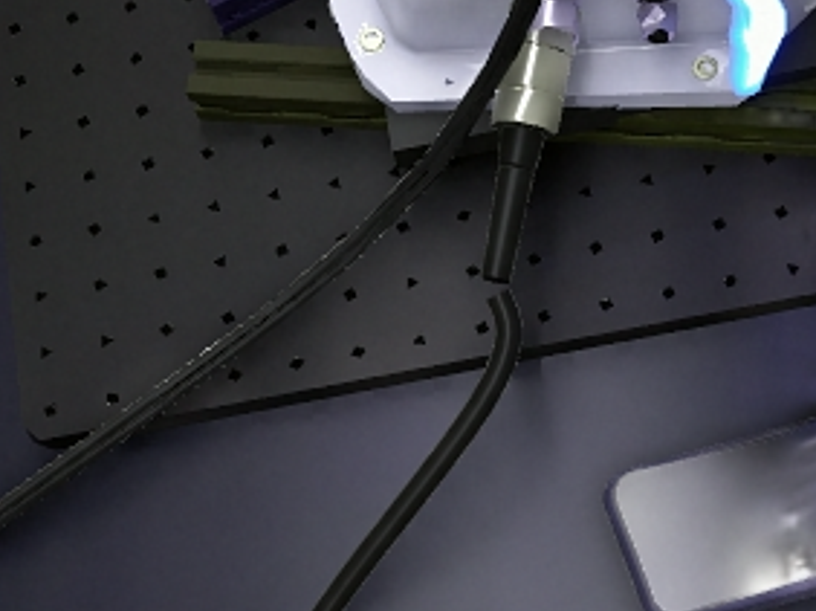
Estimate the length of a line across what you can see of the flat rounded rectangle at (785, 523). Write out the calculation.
Physical size ≈ 6.7 cm
Opposite edges: (760, 434), (806, 599)
Apparent size = sqrt((806 - 760)^2 + (599 - 434)^2) = 171 px
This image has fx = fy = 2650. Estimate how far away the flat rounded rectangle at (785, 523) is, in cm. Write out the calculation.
Depth = focal length * physical size / apparent size = 2650 * 6.7 / 171 = 103.8 cm
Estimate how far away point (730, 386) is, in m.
1.064
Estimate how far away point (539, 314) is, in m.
1.071
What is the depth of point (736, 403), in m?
1.061
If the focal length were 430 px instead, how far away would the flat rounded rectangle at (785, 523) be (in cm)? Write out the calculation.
Depth = focal length * physical size / apparent size = 430 * 6.7 / 171 = 16.8 cm
